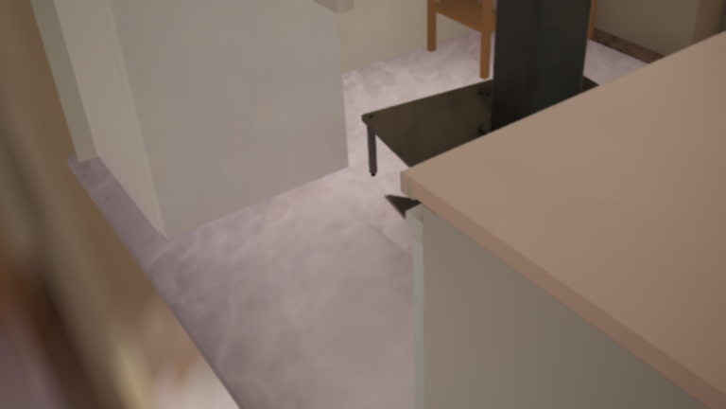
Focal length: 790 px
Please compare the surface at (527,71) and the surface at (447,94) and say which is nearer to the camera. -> surface at (527,71)
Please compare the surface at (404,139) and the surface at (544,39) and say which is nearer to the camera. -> surface at (544,39)
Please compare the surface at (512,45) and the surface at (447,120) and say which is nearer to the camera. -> surface at (512,45)
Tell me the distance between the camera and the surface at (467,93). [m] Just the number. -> 1.93
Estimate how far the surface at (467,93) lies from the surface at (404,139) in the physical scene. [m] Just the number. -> 0.26
